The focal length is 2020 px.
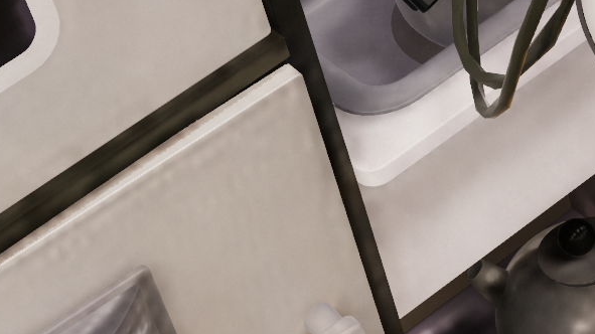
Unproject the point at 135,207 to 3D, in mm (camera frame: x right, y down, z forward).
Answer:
(-59, 15, 740)

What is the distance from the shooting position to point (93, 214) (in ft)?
2.39

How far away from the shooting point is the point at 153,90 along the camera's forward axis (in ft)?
2.37

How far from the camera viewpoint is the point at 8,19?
67.0 centimetres

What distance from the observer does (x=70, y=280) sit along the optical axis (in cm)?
73.9

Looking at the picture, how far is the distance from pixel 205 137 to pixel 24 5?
0.10m

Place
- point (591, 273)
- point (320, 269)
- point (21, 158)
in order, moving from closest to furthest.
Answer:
point (21, 158)
point (320, 269)
point (591, 273)

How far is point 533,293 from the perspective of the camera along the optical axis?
3.965 feet

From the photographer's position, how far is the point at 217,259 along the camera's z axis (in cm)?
77.7

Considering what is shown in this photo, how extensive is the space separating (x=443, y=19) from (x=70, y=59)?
263 mm

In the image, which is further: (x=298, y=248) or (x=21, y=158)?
(x=298, y=248)

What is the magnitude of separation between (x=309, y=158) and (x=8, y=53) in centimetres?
14.7

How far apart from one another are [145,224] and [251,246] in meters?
0.05

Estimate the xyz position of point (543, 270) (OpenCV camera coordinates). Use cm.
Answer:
(14.6, 6.1, 120.4)

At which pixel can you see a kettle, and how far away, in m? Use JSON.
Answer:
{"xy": [576, 236], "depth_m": 1.188}

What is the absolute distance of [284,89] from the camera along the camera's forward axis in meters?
0.75

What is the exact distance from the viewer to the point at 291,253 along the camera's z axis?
798mm

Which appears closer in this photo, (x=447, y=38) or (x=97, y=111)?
(x=97, y=111)
